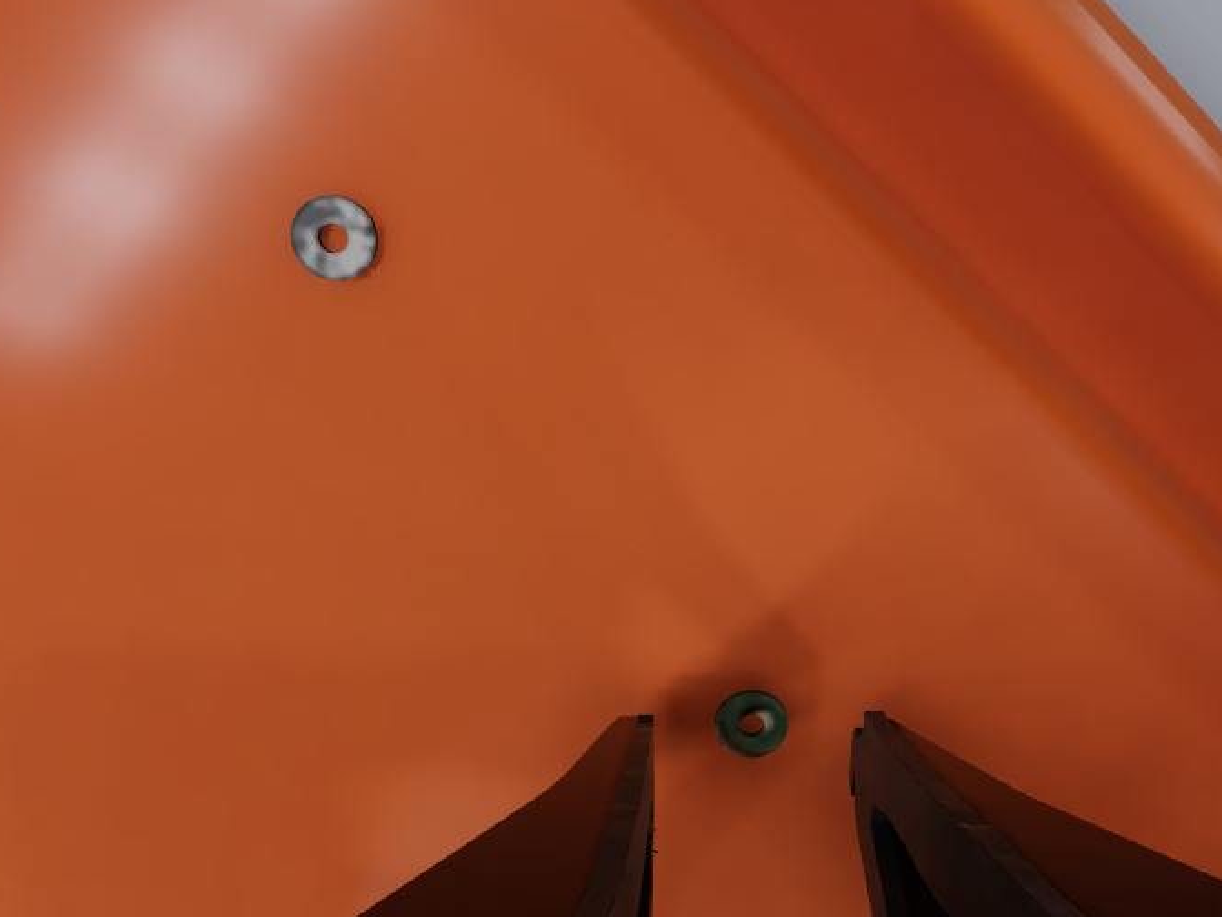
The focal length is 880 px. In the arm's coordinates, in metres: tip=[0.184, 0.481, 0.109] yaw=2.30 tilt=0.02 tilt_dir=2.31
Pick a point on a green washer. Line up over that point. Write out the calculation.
Green washer: at (771, 715)
Going straight down, the gripper lands at: (745, 708)
Offset right in the image ≈ 0.004 m
Offset up in the image ≈ -0.001 m
Image right, in the arm's axes = (cos(yaw), sin(yaw)) = (cos(2.30), sin(2.30)) = (-0.666, 0.746)
Image up, in the arm's axes = (-sin(yaw), cos(yaw)) = (-0.746, -0.666)
Move = offset right * image right + offset up * image up = 0.004 * (-0.666, 0.746) + (-0.001) * (-0.746, -0.666) = (-0.002, 0.004) m
Goal = tip + move = (0.184, 0.481) + (-0.002, 0.004) = (0.182, 0.485) m
Distance to move = sqrt((-0.002)^2 + 0.004^2) = 0.004 m
Lined up before moving (within 0.02 m)? 0.004 < 0.02, so yes
